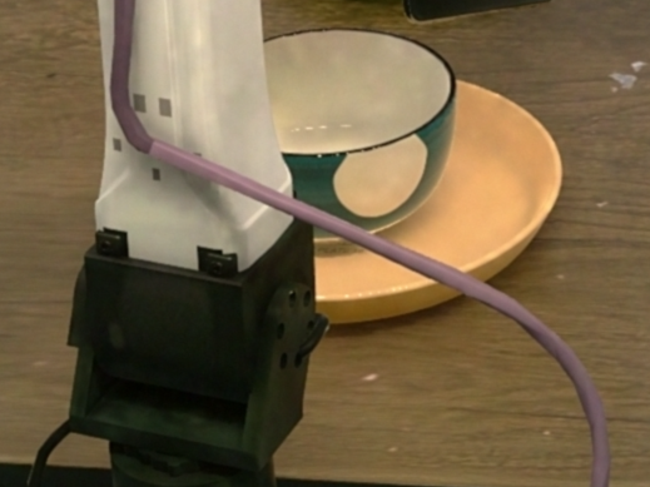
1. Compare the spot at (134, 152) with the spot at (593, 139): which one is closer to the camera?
It's the spot at (134, 152).
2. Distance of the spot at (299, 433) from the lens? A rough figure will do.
5 ft from the camera.
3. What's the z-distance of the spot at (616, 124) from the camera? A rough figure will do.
The camera is 6 ft from the spot at (616, 124).
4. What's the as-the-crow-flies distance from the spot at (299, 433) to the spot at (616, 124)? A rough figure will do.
Looks like 1 ft.
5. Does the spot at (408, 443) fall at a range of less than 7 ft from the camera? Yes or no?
yes
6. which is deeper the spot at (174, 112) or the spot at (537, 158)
The spot at (537, 158) is further away.
